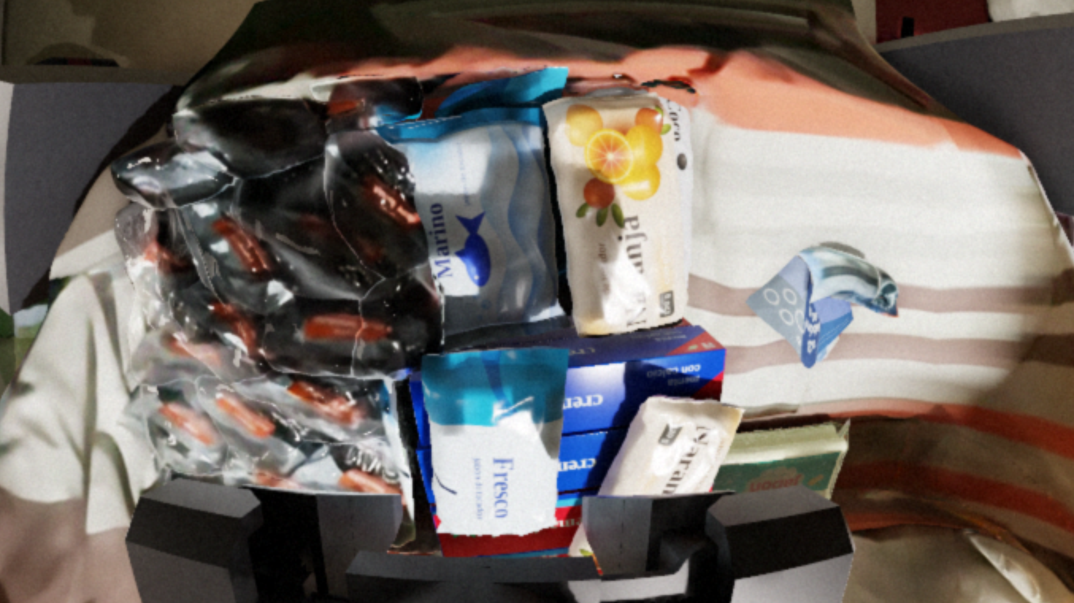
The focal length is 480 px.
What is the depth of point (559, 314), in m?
0.238
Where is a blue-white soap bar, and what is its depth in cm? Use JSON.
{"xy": [460, 195], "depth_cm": 20.8}
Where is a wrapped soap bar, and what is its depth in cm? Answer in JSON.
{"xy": [508, 408], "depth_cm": 18.9}
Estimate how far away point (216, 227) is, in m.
0.204
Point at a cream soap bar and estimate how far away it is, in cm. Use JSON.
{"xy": [624, 222], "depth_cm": 20.3}
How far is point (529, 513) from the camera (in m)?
0.210
